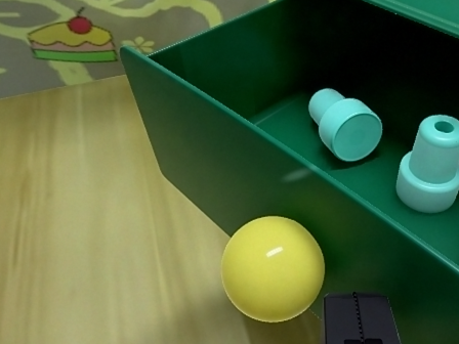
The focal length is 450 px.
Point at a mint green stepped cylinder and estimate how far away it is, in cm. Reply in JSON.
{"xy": [355, 122], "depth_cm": 20.0}
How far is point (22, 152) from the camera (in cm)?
45.9
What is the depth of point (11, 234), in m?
0.385
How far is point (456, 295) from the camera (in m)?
0.099
